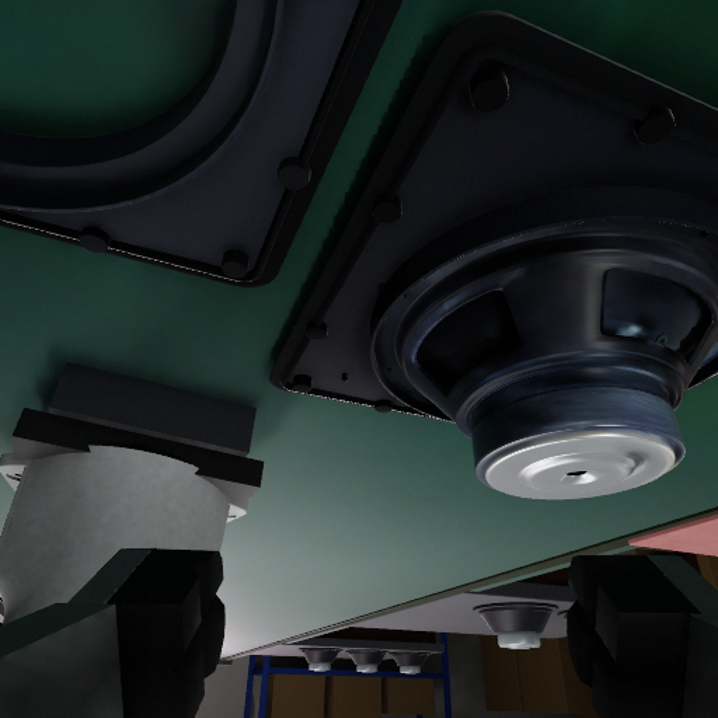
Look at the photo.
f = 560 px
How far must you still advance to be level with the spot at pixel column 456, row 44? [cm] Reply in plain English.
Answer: I'd say 12.0 cm.
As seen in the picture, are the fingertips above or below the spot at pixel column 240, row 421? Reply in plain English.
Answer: The fingertips appear below the spot at pixel column 240, row 421 in the picture.
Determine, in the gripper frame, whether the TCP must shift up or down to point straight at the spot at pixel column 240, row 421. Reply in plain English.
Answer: In the gripper frame, the vertical direction toward the spot at pixel column 240, row 421 is down.
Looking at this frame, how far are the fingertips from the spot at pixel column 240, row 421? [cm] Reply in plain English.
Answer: The gap is 36.0 cm.
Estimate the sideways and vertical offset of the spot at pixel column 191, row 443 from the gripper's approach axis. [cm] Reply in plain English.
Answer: In the tool frame, pointing the fingers straight at the spot at pixel column 191, row 443 calls for a shift of 14.4 cm left and 7.3 cm down.
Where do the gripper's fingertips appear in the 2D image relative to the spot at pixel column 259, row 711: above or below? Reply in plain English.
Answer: In the 2D image, the gripper's fingertips are above the spot at pixel column 259, row 711.
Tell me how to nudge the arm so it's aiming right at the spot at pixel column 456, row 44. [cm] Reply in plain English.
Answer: 2.2 cm right and 12.6 cm up should do it.
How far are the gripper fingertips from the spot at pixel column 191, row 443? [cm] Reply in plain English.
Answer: Roughly 35.4 cm.
